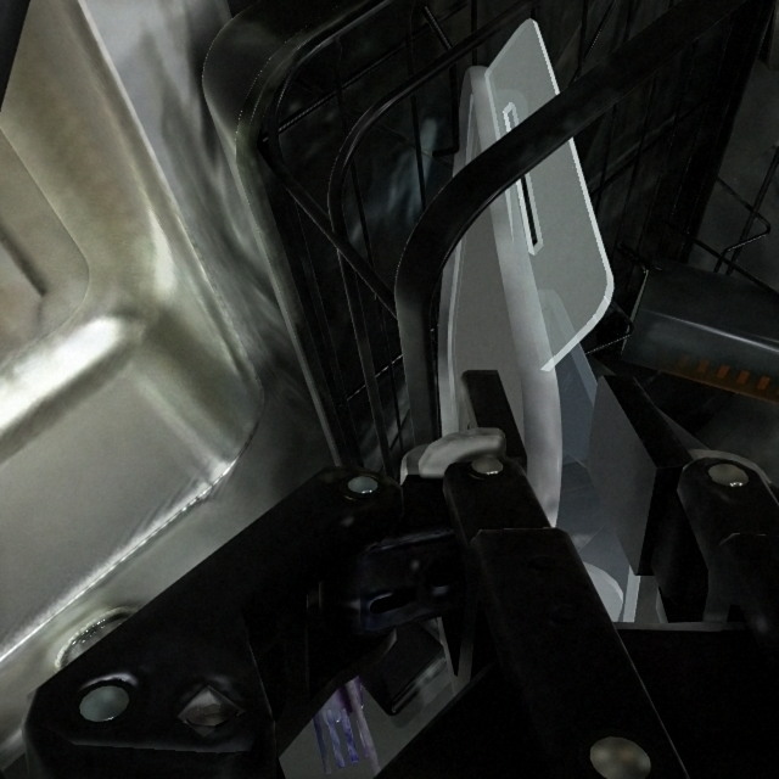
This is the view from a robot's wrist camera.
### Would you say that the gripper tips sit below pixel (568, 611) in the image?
No.

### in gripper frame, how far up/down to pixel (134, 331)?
The gripper's vertical error to pixel (134, 331), expressed in its own frame, is 96 mm down.

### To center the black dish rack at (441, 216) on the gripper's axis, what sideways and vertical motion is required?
In the gripper's frame, pointing the fingers straight at the black dish rack at (441, 216) calls for a shift of 20 mm left and 34 mm up.

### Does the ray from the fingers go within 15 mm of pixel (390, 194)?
no

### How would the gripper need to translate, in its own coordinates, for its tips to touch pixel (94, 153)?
Move the gripper 161 mm left, 10 mm up and 248 mm forward.

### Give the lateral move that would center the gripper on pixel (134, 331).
Just about 170 mm left.

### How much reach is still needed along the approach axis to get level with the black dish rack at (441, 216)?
Around 25 mm forward.

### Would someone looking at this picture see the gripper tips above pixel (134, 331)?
No.

